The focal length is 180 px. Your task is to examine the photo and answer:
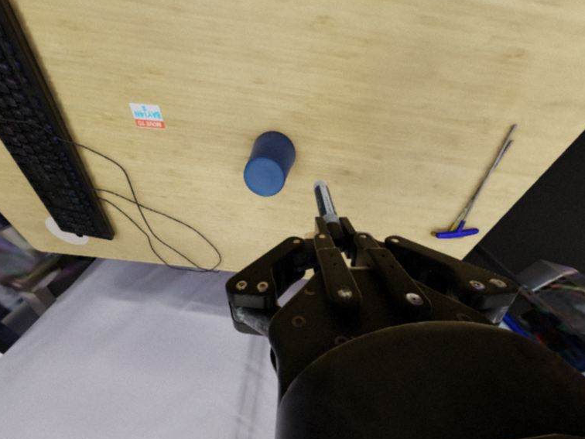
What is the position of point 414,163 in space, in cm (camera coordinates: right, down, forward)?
(24.3, -11.0, 36.5)

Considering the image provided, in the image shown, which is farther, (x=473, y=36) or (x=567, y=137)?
(x=567, y=137)

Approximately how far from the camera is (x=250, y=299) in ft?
0.261

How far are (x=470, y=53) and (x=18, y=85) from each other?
2.298ft

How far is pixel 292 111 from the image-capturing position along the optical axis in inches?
12.63

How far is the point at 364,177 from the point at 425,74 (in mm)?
179

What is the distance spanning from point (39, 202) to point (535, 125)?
1.055m

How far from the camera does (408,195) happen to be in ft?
1.326

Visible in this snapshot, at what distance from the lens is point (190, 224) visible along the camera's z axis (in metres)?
0.472

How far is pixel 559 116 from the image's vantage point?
0.312 meters

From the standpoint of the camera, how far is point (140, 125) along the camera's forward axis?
1.121 ft

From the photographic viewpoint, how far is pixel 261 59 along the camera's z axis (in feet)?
0.929

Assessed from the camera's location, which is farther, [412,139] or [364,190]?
[364,190]

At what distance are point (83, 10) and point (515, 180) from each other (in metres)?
0.793

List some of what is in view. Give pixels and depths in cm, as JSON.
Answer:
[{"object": "black keyboard", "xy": [39, 159], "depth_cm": 36.0}, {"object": "blue cup", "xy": [271, 165], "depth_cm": 25.3}]

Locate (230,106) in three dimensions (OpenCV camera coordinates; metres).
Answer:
(-0.108, -0.195, 0.320)

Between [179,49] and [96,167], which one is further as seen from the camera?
[96,167]

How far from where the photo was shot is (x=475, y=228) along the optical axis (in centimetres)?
44.1
